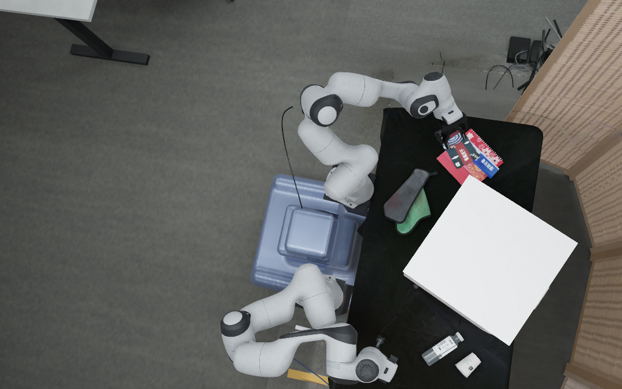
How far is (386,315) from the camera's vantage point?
223.5cm

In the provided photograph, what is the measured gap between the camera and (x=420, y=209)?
89.82 inches

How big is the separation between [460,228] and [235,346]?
0.860 m

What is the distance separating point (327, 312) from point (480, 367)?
738mm

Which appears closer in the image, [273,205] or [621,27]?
[621,27]

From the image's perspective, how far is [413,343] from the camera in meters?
2.194

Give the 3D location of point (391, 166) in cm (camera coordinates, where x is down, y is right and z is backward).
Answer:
(-12.7, 36.9, -235.3)

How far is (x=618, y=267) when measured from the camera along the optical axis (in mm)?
2413

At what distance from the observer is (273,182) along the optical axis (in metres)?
2.812

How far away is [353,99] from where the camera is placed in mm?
1810

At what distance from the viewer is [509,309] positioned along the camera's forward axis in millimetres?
1630

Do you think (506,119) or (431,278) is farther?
(506,119)

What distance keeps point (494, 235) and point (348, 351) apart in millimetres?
601

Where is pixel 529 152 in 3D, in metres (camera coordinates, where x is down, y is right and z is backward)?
(-0.186, 0.963, -2.259)

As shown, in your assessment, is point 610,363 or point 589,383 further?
point 589,383

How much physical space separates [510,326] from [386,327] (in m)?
0.696

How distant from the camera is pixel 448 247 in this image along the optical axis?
1.697 meters
